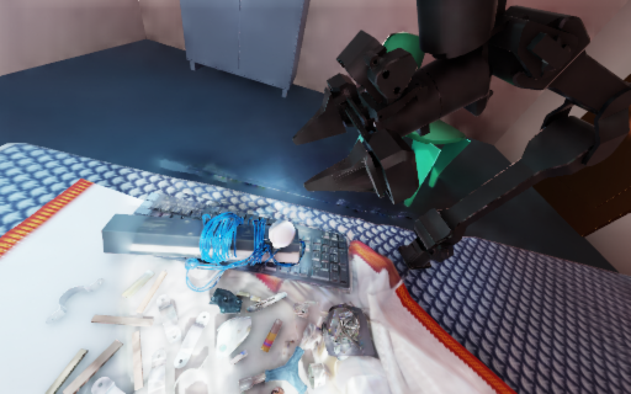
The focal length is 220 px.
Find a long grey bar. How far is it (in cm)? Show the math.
Pixel: (159, 238)
Endpoints: (150, 255), (153, 216)
Apparent span = sqrt((153 - 150)^2 + (255 - 216)^2) = 39 px
Actual span ≈ 6.6 cm
Depth = focal length * actual span / apparent span = 220 * 6.6 / 39 = 37.2 cm
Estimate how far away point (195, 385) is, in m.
0.316
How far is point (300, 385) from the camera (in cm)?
33.4
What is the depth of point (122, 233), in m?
0.355
